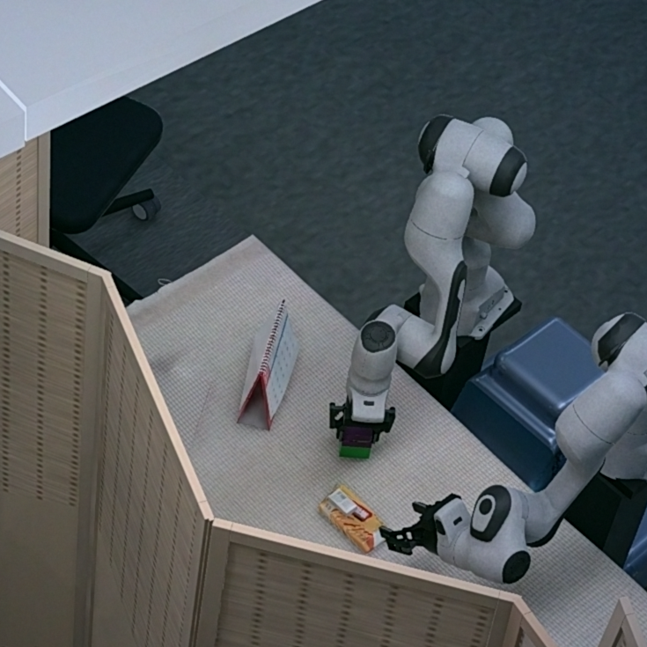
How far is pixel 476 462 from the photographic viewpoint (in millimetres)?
4549

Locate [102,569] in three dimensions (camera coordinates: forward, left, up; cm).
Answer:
(405.0, 41.4, -46.0)

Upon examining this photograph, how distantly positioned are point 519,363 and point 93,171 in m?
1.24

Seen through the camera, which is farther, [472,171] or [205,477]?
[205,477]

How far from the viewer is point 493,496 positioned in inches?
159.33

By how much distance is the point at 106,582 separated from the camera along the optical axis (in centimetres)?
403.6

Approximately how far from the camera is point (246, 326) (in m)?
4.72

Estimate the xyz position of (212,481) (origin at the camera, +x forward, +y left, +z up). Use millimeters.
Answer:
(4445, 228, -326)

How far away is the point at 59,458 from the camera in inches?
154.53

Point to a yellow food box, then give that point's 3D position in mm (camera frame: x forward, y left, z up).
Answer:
(359,534), at (4376, -73, -427)

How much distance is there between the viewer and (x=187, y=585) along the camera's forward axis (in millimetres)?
3436

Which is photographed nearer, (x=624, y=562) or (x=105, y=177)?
(x=624, y=562)

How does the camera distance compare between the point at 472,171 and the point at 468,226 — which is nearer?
the point at 472,171

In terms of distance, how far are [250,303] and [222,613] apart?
145.4cm

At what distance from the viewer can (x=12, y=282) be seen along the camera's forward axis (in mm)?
3597

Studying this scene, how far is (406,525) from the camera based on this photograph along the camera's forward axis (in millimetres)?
4431

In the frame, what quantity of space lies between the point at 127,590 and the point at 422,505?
2.258ft

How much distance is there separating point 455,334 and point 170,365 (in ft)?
2.23
